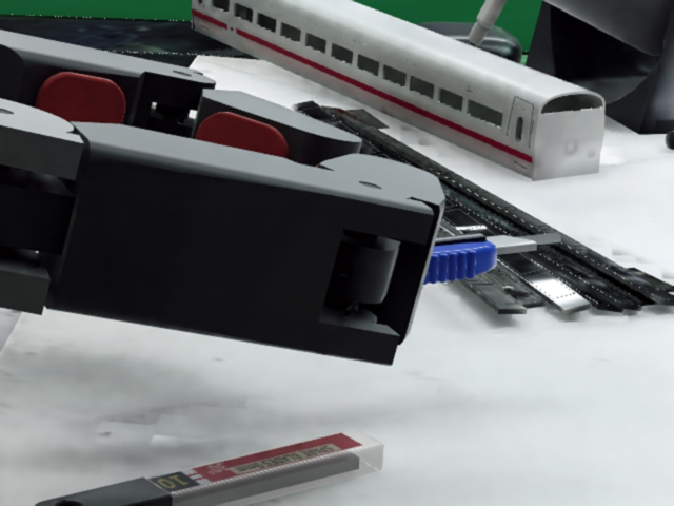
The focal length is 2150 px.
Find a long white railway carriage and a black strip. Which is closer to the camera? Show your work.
Long white railway carriage: pixel (397, 57), depth ≈ 94.7 cm
Black strip: pixel (605, 290), depth ≈ 73.3 cm
Depths: 73.3 < 94.7
Closer: black strip
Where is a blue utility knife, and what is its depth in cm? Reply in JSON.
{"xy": [480, 253], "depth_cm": 62.5}
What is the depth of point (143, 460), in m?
0.590
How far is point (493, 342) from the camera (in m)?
0.692
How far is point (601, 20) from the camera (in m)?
0.966
